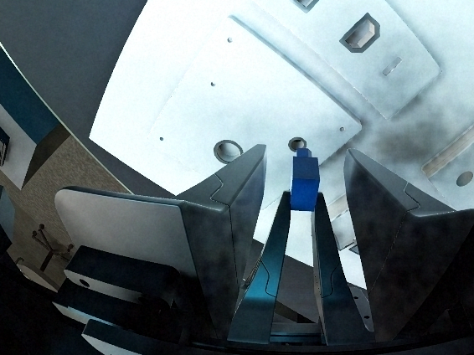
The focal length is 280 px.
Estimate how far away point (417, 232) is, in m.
0.05
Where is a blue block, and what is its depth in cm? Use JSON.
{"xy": [299, 187], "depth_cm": 12.2}
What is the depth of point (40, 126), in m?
0.24
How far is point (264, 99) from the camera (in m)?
0.17
